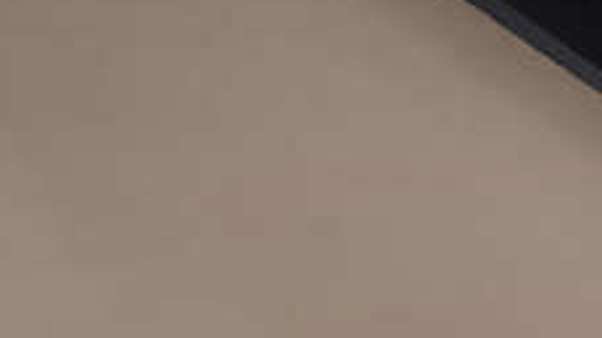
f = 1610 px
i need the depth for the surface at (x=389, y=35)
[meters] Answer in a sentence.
In this image, the depth of the surface at (x=389, y=35) is roughly 0.31 meters.

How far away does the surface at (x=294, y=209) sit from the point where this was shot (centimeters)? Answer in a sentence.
The z-distance from the camera to the surface at (x=294, y=209) is 34 centimeters.

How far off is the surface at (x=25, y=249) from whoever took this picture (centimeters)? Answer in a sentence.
The surface at (x=25, y=249) has a depth from the camera of 33 centimeters.

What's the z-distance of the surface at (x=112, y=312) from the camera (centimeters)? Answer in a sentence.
From the lens, the surface at (x=112, y=312) is about 35 centimeters away.

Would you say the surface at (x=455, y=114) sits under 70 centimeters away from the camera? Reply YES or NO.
YES

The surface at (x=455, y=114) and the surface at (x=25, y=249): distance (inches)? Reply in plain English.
Straight-line distance, the surface at (x=455, y=114) to the surface at (x=25, y=249): 4 inches.

